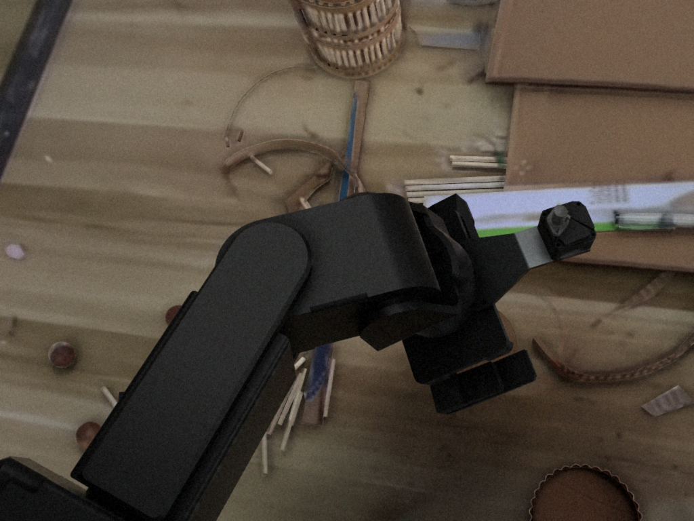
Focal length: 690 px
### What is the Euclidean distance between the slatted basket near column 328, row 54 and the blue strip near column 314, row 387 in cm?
33.5 cm.

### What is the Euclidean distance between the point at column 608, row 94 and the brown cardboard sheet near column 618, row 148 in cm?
5.7 cm.

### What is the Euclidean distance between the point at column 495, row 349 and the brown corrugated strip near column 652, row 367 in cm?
19.3 cm.

